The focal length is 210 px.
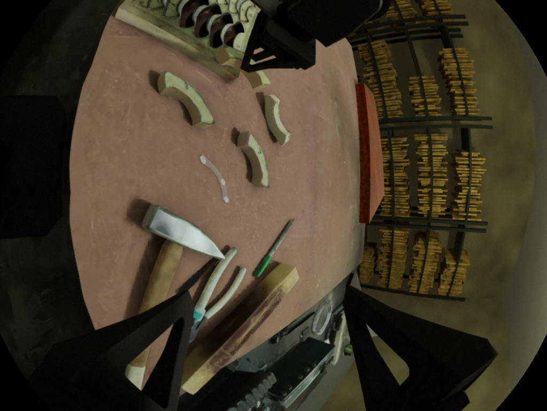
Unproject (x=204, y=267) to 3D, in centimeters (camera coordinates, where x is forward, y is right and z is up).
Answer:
(26.8, -9.5, -8.5)

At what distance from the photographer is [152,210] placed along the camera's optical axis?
194mm

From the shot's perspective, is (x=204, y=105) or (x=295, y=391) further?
(x=295, y=391)

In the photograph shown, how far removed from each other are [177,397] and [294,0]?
287 millimetres

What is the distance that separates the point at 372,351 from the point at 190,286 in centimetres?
24.1

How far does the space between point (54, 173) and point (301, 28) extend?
3.308 feet

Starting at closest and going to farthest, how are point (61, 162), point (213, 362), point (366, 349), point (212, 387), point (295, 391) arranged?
1. point (366, 349)
2. point (213, 362)
3. point (212, 387)
4. point (295, 391)
5. point (61, 162)

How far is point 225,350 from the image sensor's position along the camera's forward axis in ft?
0.81

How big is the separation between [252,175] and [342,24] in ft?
0.83

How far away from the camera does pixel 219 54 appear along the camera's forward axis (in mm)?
211

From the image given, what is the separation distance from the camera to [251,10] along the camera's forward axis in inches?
10.79

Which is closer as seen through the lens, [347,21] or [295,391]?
[347,21]

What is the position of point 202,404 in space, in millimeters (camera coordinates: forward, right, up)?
(249, -135, -376)

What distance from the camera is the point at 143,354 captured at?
6.69 inches

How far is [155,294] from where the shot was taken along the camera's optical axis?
19.2 cm

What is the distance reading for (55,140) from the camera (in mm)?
495

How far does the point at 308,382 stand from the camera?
0.41 meters
